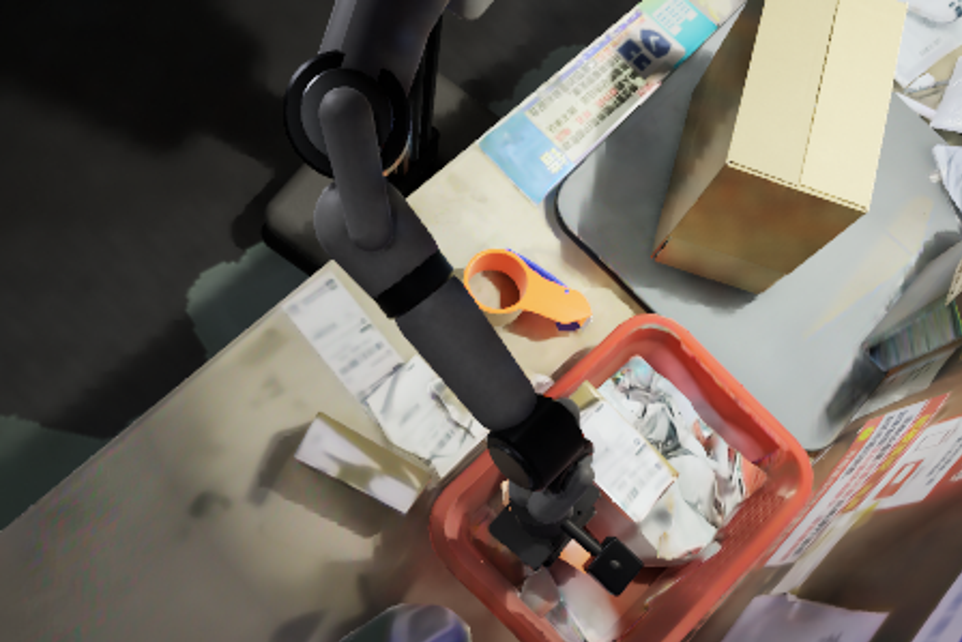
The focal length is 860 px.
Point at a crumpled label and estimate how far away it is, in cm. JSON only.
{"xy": [421, 415], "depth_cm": 101.5}
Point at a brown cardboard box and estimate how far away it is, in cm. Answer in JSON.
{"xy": [754, 181], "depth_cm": 85.8}
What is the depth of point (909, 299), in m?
1.077
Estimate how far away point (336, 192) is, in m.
0.615
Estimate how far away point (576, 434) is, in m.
0.688
